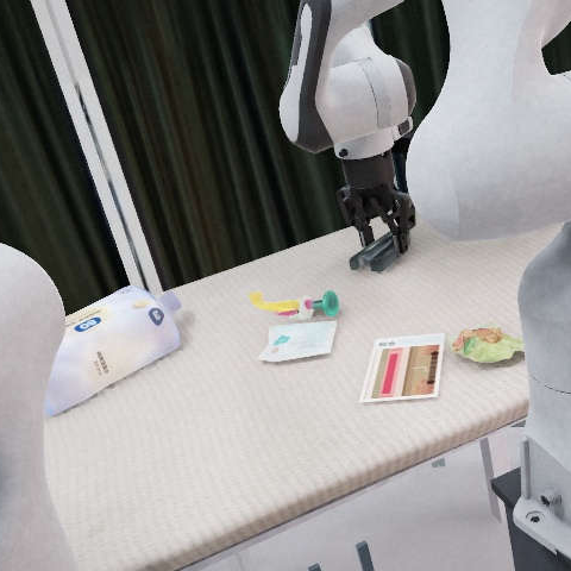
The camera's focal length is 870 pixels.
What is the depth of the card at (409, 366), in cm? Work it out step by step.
True span ≈ 9.1 cm
Endpoints: (367, 370), (441, 364)
Apparent span = sqrt((441 - 367)^2 + (370 - 364)^2) = 74 px
Distance = focal length * true span / apparent span = 870 * 9.1 / 74 = 107.0 cm
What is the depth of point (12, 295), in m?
0.564
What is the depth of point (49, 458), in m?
1.051
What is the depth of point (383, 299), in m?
1.238
